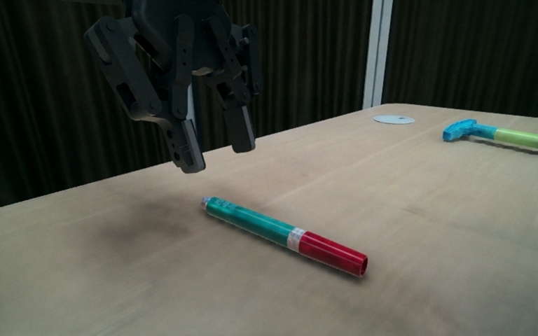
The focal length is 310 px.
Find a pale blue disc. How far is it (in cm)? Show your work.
Pixel: (404, 120)
Opposite edges: (375, 119), (412, 119)
Apparent span = 412 − 375 = 37 px
Physical span ≈ 7.0 cm
Distance = focal length × physical span ÷ apparent span = 310 × 7.0 ÷ 37 = 58.6 cm
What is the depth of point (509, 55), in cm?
72.5
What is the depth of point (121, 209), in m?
0.283
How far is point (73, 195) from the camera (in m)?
0.312
